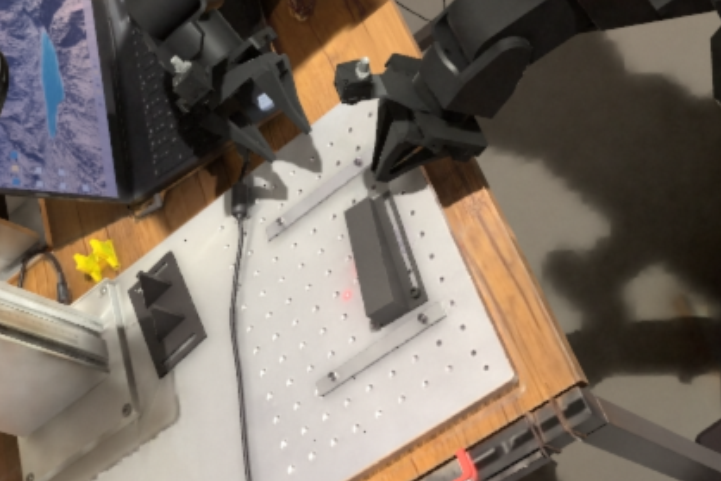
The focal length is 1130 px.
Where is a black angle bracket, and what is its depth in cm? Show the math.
Location: (375, 233)
Edges: (355, 268), (411, 250)
Size in the image = √((411 - 355)² + (268 - 250)²) = 59 px
True size ≈ 5.2 cm
Depth = focal length · true size / size in the image = 1130 · 5.2 / 59 = 99.6 cm
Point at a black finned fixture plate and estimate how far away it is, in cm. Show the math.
Location: (173, 306)
Edges: (148, 270), (183, 358)
Size in the image = √((183 - 148)² + (358 - 270)²) = 95 px
True size ≈ 9.8 cm
Depth = focal length · true size / size in the image = 1130 · 9.8 / 95 = 116.6 cm
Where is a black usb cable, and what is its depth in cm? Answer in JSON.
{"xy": [238, 190], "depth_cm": 116.2}
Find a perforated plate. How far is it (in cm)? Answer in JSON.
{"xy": [288, 419], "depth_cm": 103.0}
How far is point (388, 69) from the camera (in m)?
0.984
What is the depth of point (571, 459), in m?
1.668
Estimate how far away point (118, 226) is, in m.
1.313
